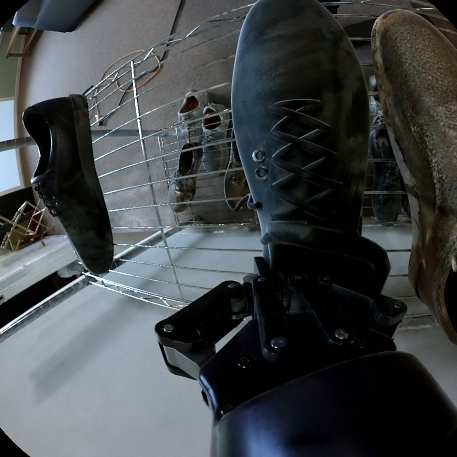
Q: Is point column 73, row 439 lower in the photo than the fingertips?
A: yes
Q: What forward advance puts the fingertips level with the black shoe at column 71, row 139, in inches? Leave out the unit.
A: 4.2
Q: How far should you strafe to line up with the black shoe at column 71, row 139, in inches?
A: 10.8 to the left
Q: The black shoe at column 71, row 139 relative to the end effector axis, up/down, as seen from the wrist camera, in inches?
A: 5.8 up
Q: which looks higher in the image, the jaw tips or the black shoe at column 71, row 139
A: the black shoe at column 71, row 139
